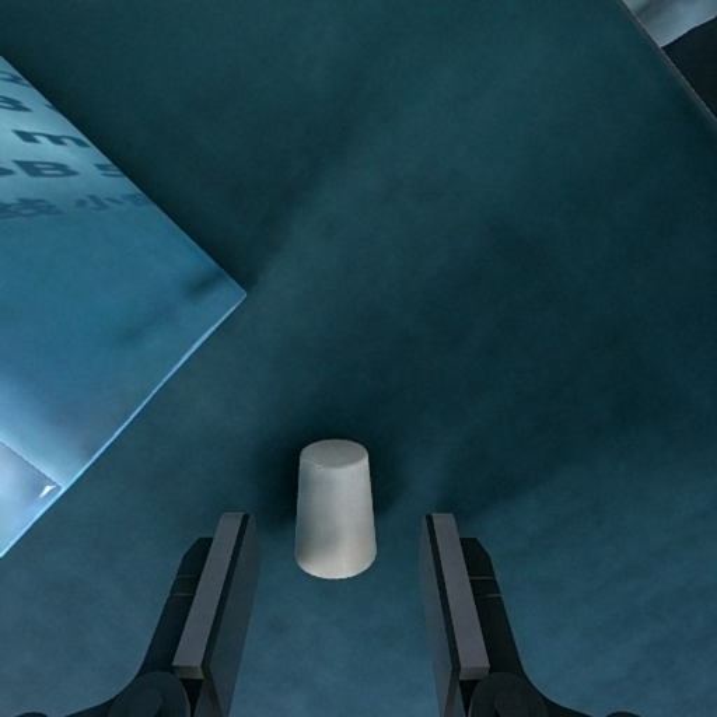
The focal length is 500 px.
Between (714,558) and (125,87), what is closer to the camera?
(125,87)

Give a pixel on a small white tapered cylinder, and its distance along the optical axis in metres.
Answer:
[342,530], 0.113 metres

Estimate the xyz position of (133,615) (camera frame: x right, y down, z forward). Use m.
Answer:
(-0.066, 0.075, 0.145)

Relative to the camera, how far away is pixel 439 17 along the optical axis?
0.309ft

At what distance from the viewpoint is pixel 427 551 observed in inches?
4.45

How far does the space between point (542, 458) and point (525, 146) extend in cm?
7.5

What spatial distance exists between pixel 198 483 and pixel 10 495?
91mm

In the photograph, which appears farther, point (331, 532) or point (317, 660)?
point (317, 660)

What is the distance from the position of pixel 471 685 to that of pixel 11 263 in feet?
0.314

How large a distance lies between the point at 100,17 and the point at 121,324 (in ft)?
0.228

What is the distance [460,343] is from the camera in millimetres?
117

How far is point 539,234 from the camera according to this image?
10.8 centimetres

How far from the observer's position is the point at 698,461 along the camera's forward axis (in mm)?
128

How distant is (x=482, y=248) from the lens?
109 mm

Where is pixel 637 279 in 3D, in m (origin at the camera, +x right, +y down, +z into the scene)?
(0.063, -0.018, 0.111)

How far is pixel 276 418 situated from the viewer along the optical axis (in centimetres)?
12.3

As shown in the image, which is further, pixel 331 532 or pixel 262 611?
pixel 262 611

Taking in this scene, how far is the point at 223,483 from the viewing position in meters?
0.130
